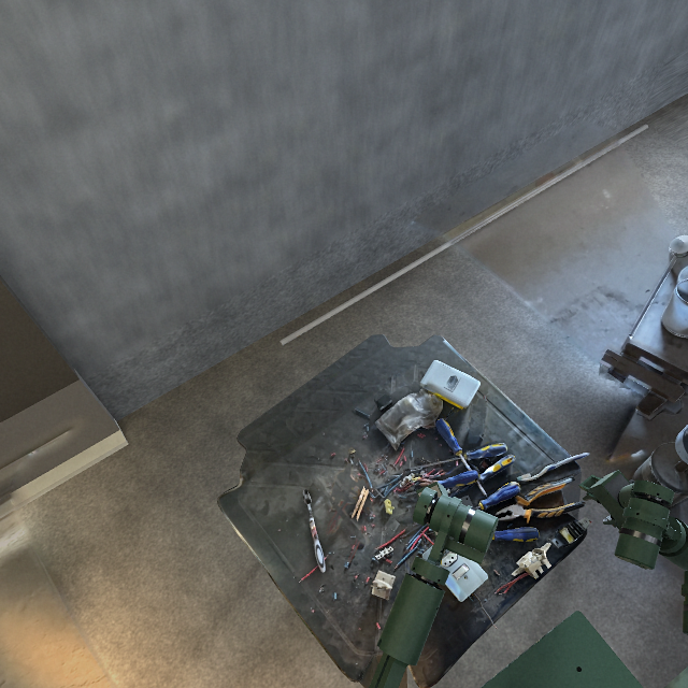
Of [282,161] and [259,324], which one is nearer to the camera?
[282,161]

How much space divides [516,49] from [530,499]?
1.496 m

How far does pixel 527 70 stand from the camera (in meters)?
2.287

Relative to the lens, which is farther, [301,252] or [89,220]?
[301,252]

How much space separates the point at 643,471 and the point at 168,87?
1733mm

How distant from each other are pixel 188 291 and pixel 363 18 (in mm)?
937

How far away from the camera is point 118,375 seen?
2.193 metres

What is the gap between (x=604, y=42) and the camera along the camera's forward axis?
243.4 centimetres

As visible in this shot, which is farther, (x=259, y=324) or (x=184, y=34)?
(x=259, y=324)

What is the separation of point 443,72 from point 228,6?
79.6cm

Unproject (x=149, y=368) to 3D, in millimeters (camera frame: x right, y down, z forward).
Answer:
(-653, 81, 2259)

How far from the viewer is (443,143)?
2.309 meters

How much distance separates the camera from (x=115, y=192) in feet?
5.494

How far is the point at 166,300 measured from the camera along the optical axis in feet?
6.775

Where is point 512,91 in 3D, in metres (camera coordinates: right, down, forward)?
(0.583, -0.873, 2.325)

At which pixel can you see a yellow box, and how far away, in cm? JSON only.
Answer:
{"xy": [459, 383], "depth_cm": 153.8}

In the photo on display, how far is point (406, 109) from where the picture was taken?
2.076 metres

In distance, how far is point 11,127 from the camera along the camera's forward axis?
1.406 m
